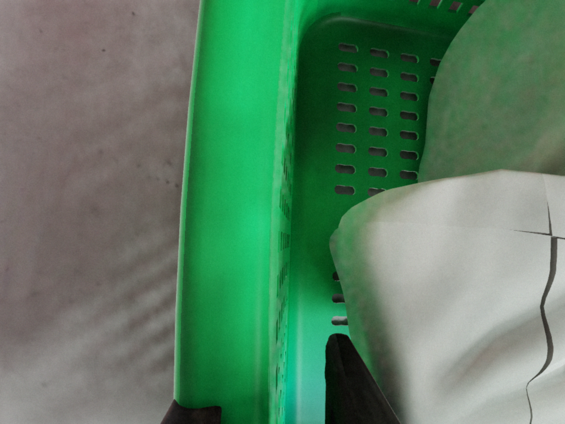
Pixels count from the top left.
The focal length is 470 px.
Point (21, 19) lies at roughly 17 centimeters from the camera.
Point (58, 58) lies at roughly 18 centimeters from the camera.
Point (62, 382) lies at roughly 17 centimeters from the camera.
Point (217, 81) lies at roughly 9 centimeters from the camera.
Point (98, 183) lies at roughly 18 centimeters from the camera.
